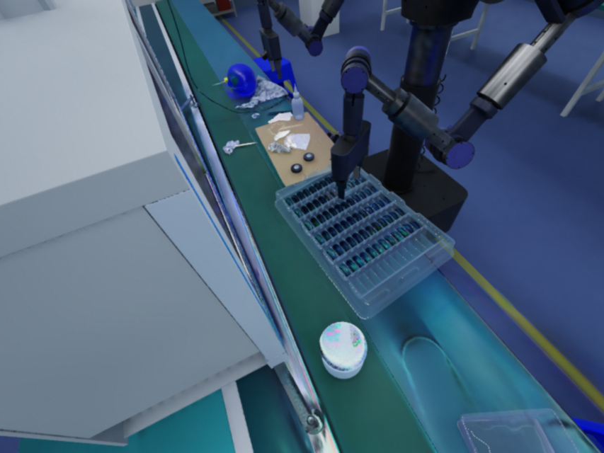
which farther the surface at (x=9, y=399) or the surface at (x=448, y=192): The surface at (x=448, y=192).
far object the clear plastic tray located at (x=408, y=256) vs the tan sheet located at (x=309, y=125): The tan sheet.
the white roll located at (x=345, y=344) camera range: 558 mm.
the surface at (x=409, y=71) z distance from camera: 1051 mm.
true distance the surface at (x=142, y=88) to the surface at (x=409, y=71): 1074 mm.
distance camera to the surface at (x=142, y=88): 285 mm.
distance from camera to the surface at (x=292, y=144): 1124 mm.
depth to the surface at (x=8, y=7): 538 mm.
